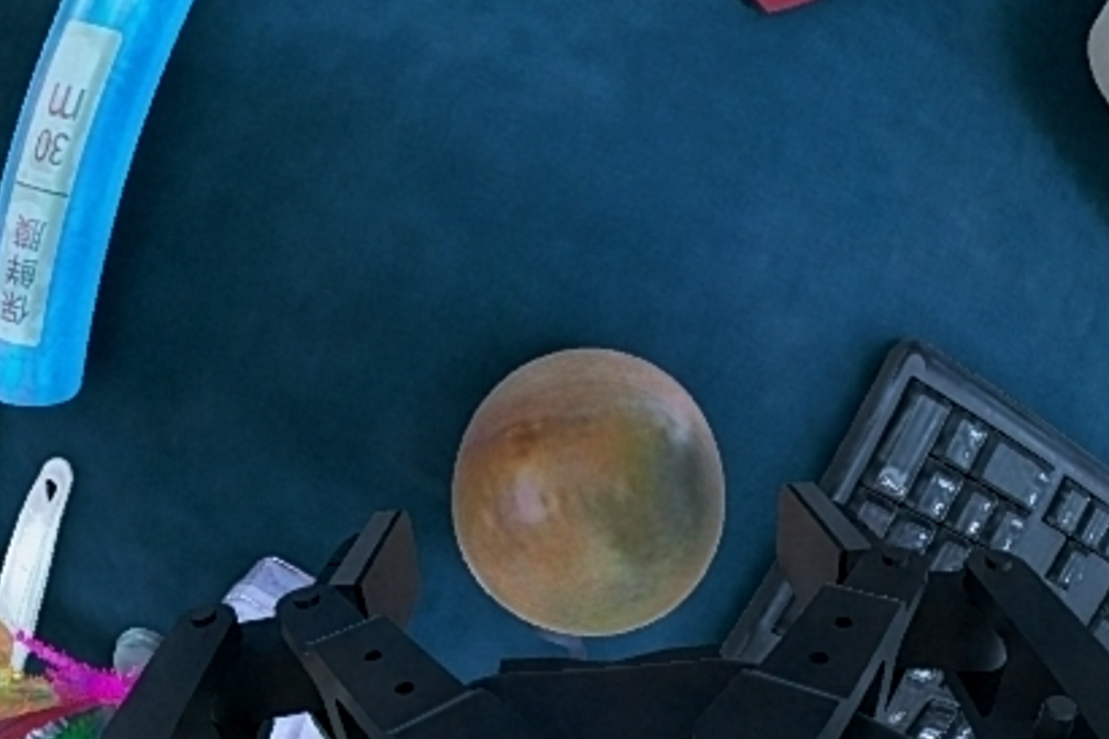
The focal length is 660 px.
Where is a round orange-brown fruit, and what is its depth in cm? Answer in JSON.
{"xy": [574, 512], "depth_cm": 14.7}
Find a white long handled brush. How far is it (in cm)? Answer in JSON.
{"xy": [33, 550], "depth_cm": 19.8}
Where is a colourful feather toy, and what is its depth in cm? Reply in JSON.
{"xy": [22, 707], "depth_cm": 16.6}
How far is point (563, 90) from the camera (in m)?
0.176
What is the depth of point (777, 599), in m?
0.209
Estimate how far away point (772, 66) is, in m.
0.175
